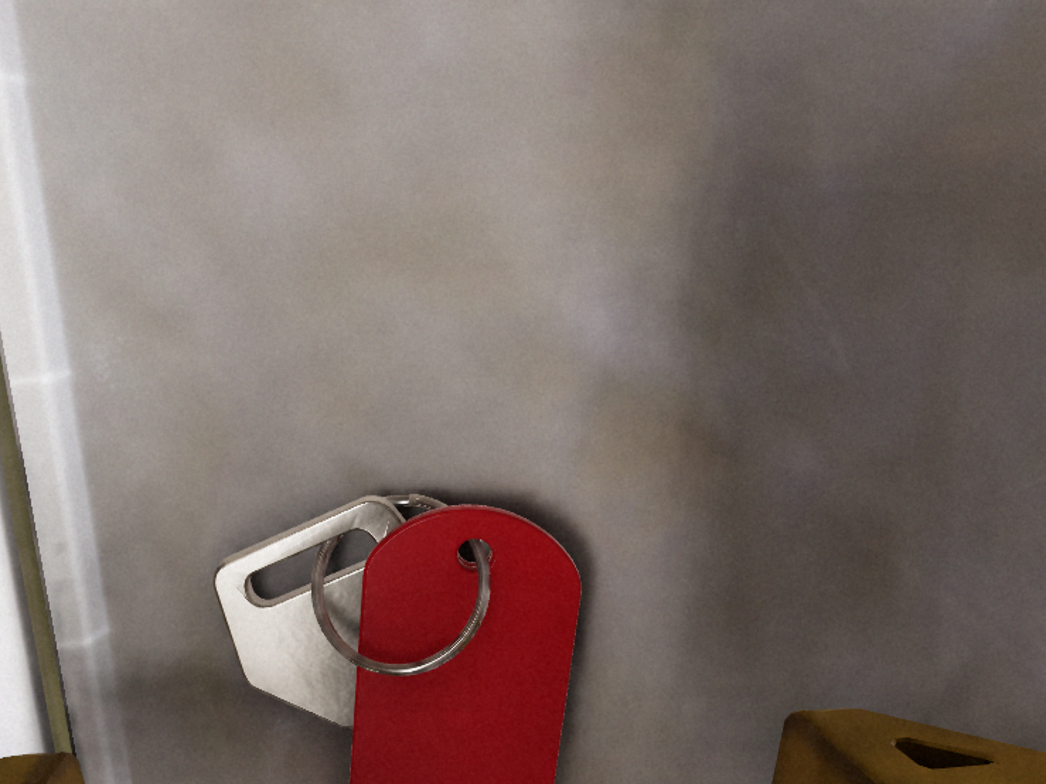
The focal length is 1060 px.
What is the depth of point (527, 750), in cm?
11.1
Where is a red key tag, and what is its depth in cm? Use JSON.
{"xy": [388, 643], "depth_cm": 10.8}
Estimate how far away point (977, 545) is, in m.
0.11
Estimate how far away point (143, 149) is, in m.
0.10
